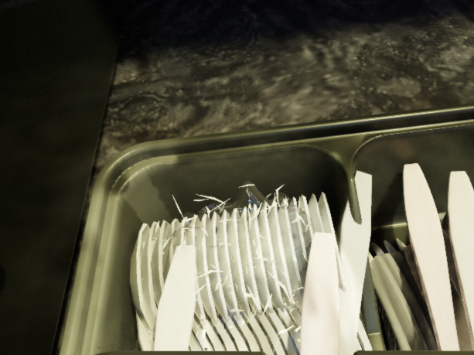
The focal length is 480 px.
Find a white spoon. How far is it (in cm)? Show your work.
Position in the image: (179, 283)
Edges: (160, 297), (195, 302)
Apparent span = √((195 - 160)² + (302 - 297)²) = 35 px
Physical span ≈ 1.4 cm
Depth = focal length × physical span / apparent span = 480 × 1.4 / 35 = 19.2 cm
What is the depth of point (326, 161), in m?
0.227
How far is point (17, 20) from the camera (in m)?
0.221
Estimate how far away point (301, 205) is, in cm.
21.6
